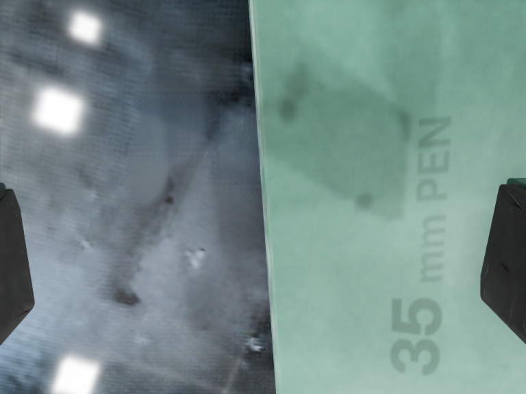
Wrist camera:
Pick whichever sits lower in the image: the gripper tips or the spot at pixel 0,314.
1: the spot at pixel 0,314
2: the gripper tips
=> 1
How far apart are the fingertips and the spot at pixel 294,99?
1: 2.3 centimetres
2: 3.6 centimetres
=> 2
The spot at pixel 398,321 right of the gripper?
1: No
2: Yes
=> 2
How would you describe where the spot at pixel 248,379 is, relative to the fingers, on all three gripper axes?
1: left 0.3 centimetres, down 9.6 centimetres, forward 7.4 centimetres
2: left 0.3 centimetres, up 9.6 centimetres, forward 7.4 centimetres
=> 1
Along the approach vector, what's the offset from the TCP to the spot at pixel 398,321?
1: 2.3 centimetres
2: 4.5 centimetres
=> 1
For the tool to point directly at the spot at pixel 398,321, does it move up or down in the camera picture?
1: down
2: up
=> 1
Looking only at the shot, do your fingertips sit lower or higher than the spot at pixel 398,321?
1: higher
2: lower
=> 1
